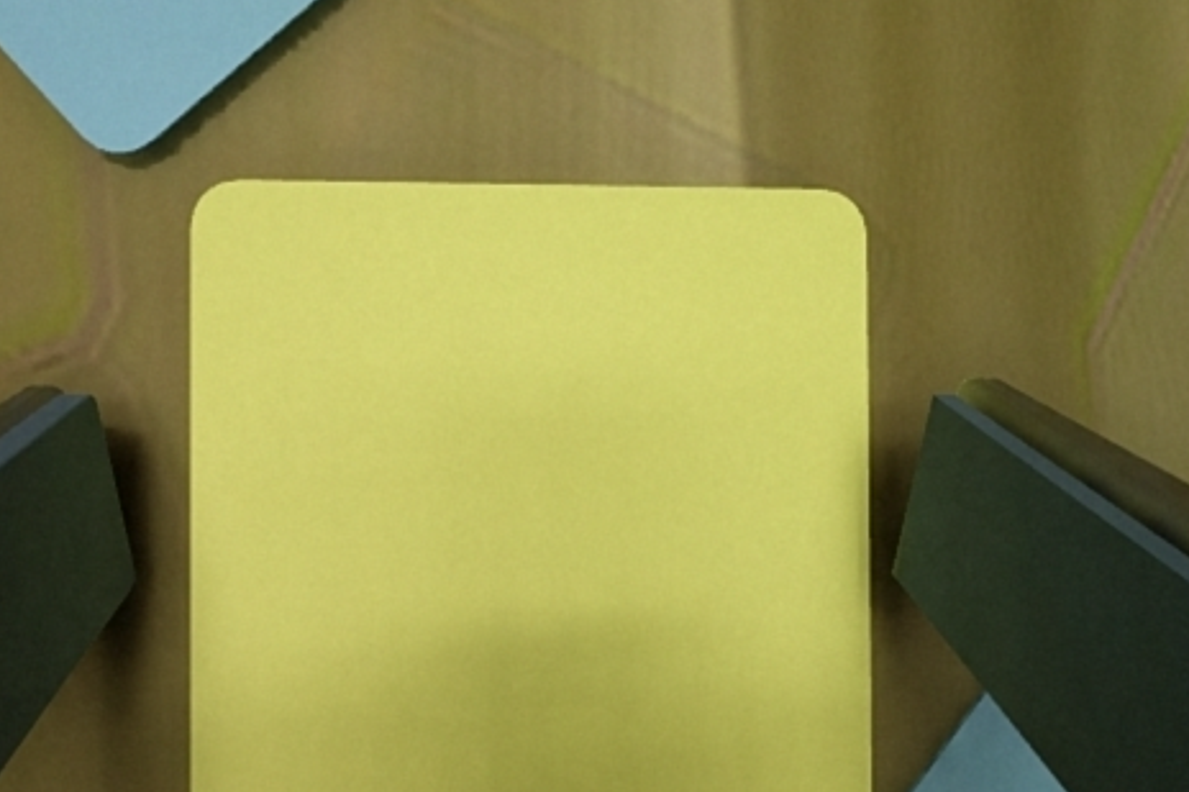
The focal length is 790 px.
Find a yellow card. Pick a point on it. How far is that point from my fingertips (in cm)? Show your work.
Where the fingertips would meet: pixel (509, 488), depth ≈ 7.9 cm
Yellow card: pixel (588, 570), depth ≈ 8.8 cm
Ahead = object depth − fingertip depth = 8.8 − 7.9 = 0.9 cm
Right of the fingertips ≈ 0.9 cm
Down from the fingertips ≈ 1.0 cm
Straight-line distance = √(ahead² + right² + down²) = √(0.9² + 0.9² + 1.0²) = 1.6 cm
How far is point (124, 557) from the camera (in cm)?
8.1
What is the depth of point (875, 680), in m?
0.09
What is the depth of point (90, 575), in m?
0.07
